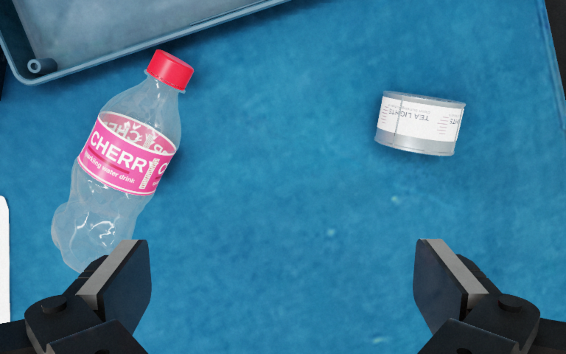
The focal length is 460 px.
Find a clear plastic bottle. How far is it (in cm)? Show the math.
Location: (119, 139)
Endpoints: (68, 266), (163, 82)
Size in the image = √((163 − 68)² + (266 − 82)²) = 207 px
Physical size ≈ 14.8 cm
Depth = focal length × physical size ÷ size in the image = 460 × 14.8 ÷ 207 = 32.9 cm
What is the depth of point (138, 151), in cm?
31.2
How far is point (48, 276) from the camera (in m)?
0.398
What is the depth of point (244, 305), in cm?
40.5
